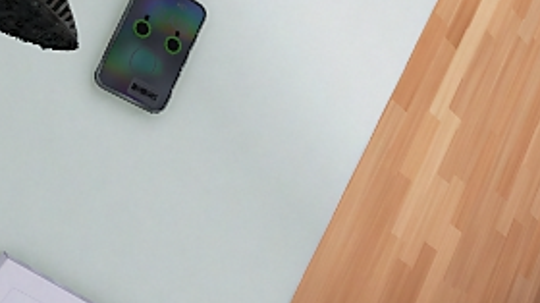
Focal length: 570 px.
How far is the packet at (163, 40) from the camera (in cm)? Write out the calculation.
Actual size ≈ 5.6 cm
Opposite edges: (119, 19), (190, 53)
Size in pixels = √((190 − 119)² + (53 − 19)²) = 79 px
Depth = focal length × actual size / size in pixels = 570 × 5.6 / 79 = 40.4 cm
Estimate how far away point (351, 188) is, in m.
1.539
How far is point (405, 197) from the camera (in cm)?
165.2
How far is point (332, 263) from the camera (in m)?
1.510
